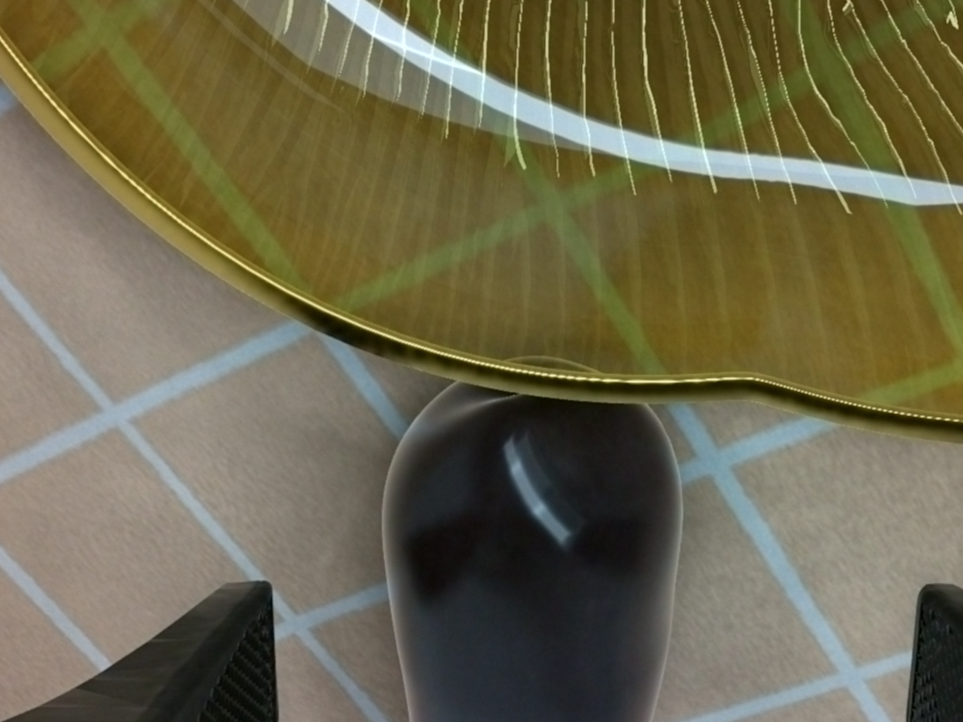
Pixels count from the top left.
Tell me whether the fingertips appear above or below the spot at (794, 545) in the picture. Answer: below
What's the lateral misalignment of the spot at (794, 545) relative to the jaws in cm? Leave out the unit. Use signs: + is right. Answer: +3.3
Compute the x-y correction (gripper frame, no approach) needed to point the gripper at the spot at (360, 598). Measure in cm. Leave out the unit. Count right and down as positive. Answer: (-3.6, +1.5)
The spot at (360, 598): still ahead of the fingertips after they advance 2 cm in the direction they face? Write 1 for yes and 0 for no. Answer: 1
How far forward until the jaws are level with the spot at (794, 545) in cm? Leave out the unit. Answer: 3.3
